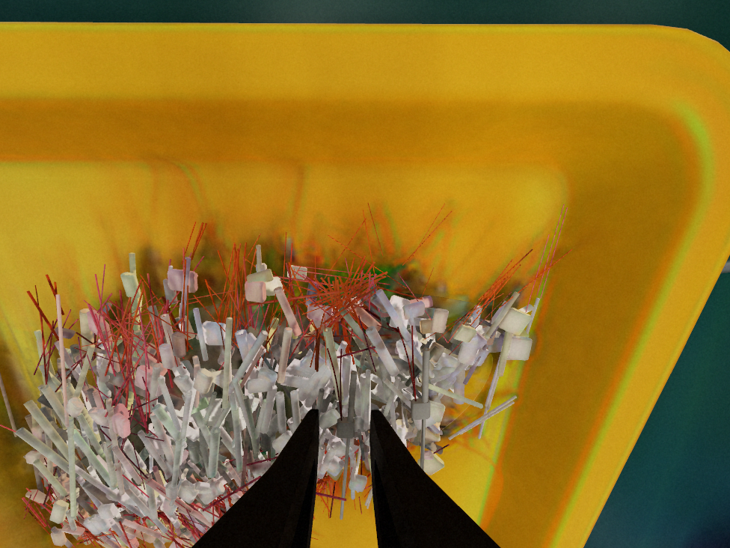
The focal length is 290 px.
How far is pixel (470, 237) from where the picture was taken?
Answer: 10.7 cm
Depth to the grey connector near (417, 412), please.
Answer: 9.8 cm
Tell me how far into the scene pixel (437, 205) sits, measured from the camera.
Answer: 10.3 cm
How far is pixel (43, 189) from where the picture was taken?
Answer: 9.0 cm
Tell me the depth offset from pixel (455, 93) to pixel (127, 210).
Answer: 2.9 cm
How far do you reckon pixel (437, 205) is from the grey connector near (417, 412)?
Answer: 7.1 cm
